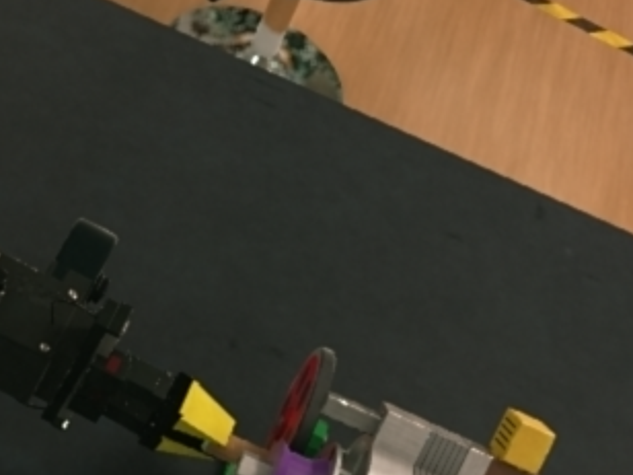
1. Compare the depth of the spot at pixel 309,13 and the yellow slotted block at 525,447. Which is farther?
spot at pixel 309,13
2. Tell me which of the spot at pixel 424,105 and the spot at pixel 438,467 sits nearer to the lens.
spot at pixel 438,467
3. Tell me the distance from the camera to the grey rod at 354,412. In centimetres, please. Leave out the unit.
63.0
